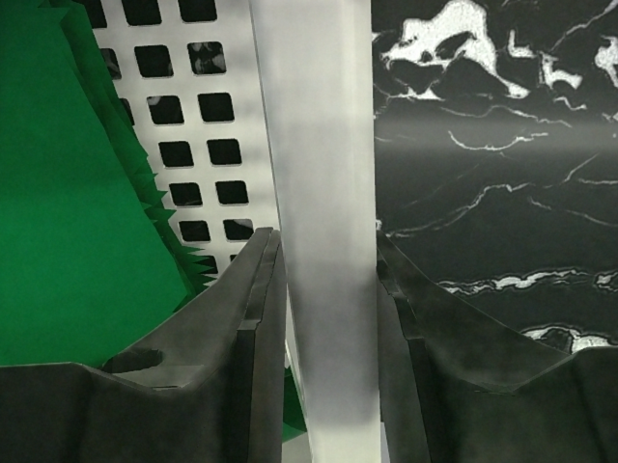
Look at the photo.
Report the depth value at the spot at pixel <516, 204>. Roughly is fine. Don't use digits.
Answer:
twenty-eight centimetres
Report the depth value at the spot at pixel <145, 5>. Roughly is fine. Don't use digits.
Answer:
twenty-three centimetres
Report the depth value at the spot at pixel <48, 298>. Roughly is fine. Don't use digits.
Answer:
twenty-three centimetres
